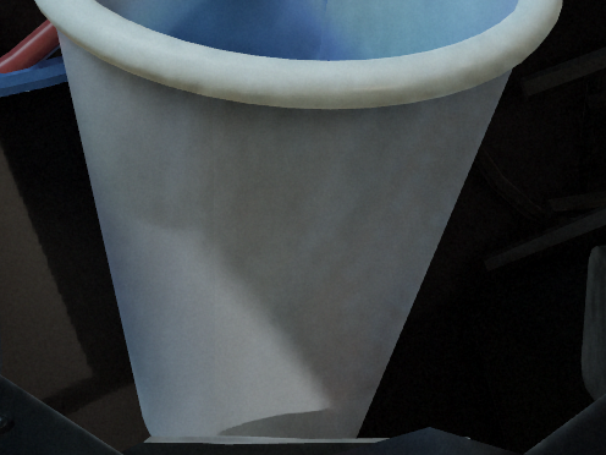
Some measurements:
Say the depth of the white cup located at column 306, row 233. Answer: approx. 6.4 in
I want to know how far the spot at pixel column 409, row 10 is from the white cup located at column 306, row 233. Answer: approx. 2.5 in
Along the viewing direction, how far away is the spot at pixel column 38, row 383? Answer: approx. 9.6 in
distance camera the spot at pixel column 409, row 137 Answer: approx. 6.1 in
How far is the spot at pixel column 308, row 343 to the spot at pixel column 409, row 137? Answer: approx. 1.9 in
What's the range from the camera to the spot at pixel column 446, row 209? Answer: approx. 7.1 in
What's the camera's distance to the spot at pixel column 308, row 343? Answer: approx. 7.3 in
